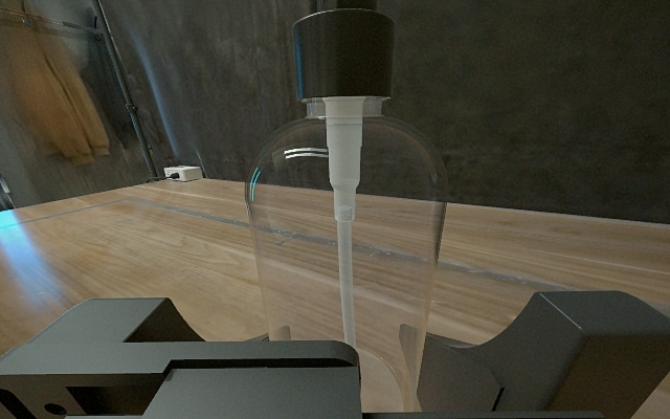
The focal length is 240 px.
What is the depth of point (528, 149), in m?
0.44
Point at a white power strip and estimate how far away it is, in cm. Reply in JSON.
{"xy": [194, 173], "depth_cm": 89.9}
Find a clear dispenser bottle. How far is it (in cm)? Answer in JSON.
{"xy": [373, 264], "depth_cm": 6.0}
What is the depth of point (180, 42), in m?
0.74
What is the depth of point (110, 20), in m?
0.86
